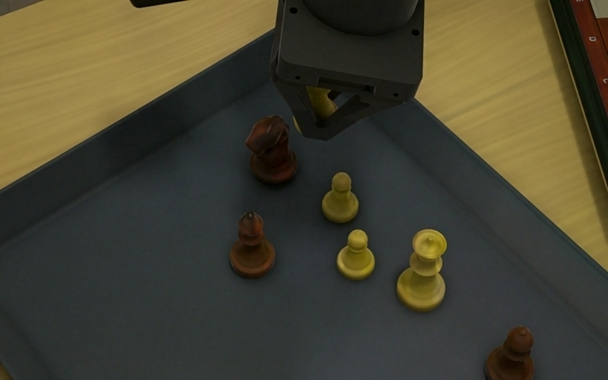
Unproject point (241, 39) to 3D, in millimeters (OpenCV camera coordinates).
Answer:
(-41, -100, 734)

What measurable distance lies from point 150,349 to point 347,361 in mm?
107

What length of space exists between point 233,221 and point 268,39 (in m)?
0.125

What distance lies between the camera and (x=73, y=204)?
655mm

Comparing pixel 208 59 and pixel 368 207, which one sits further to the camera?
pixel 208 59

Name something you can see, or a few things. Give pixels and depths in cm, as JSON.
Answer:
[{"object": "yellow chess pawn", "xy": [346, 202], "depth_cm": 64.1}]

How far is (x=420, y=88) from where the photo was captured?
712 mm

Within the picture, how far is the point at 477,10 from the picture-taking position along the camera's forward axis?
751mm

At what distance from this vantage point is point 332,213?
25.41 inches

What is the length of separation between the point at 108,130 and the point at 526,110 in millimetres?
261

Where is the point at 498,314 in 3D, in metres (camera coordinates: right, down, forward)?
(0.108, 0.069, 0.616)

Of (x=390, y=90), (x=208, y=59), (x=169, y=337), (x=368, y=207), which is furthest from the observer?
(x=208, y=59)

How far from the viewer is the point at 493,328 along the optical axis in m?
0.611

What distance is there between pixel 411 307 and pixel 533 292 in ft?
0.232

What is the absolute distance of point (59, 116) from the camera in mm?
697

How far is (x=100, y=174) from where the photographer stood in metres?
0.661

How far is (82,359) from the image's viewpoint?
599 millimetres

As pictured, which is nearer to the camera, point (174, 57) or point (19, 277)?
point (19, 277)
